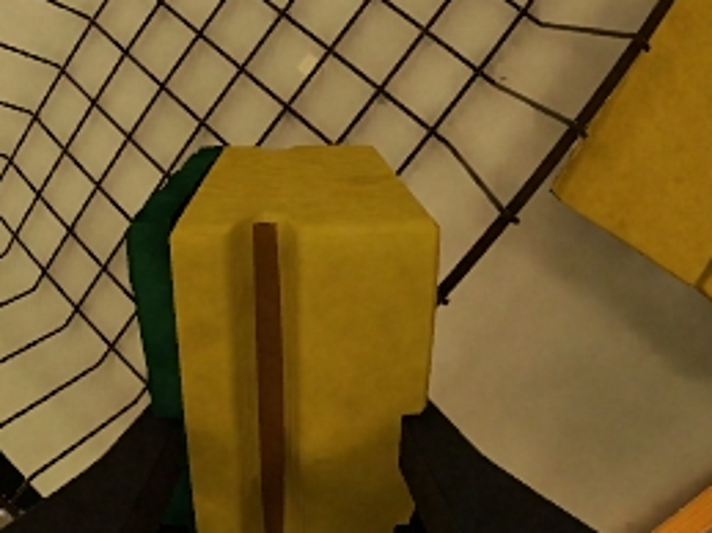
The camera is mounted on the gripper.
**distance camera the point at <314, 248>
[cm] No need to be exact.**
Roughly 8 centimetres.

**distance camera the point at <567, 226>
[cm] No need to be exact.**
Roughly 25 centimetres.

**distance camera the black wire rack at <493, 229>
[cm] No need to be exact.**
Roughly 18 centimetres.

**distance camera the point at <221, 273>
[cm] No need to be exact.**
Roughly 8 centimetres.

**distance camera the point at <276, 125>
[cm] No need to be exact.**
Roughly 27 centimetres.

**distance camera the point at <427, 311>
[cm] No need to be exact.**
Roughly 8 centimetres.

**I'd like the distance from the camera to the point at <460, 309>. [cm] No need to be exact.**
The camera is 27 centimetres from the point at <460, 309>.

